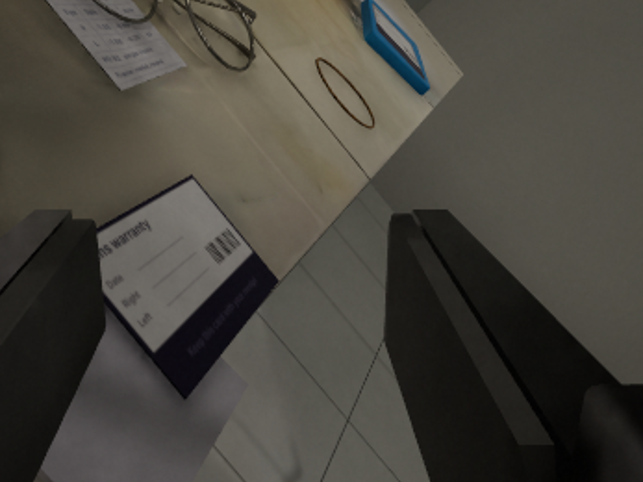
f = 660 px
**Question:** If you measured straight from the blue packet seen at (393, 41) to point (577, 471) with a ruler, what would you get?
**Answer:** About 692 millimeters.

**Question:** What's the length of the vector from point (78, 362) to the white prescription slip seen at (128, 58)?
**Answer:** About 244 millimeters.

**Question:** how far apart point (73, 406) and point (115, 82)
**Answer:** About 150 millimeters.

